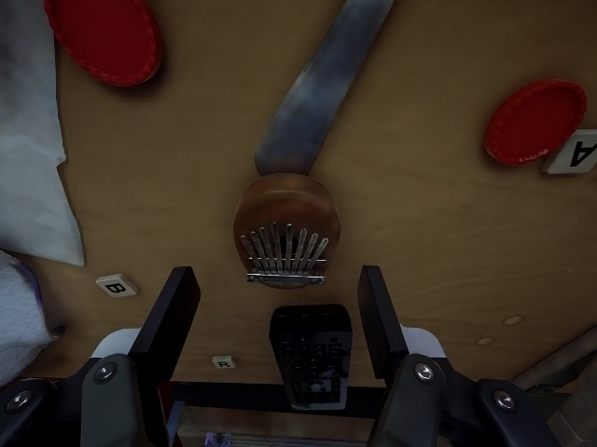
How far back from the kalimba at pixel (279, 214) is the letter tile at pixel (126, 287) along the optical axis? 2.2 inches
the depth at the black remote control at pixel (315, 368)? 7.5 inches
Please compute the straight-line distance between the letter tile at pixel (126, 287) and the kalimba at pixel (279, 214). 5.0 inches
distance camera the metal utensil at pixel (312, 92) 3.6 inches
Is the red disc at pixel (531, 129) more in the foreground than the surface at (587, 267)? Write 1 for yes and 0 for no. 1
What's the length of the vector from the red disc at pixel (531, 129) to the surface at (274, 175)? 4.1 inches
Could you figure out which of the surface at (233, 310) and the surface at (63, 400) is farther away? the surface at (233, 310)
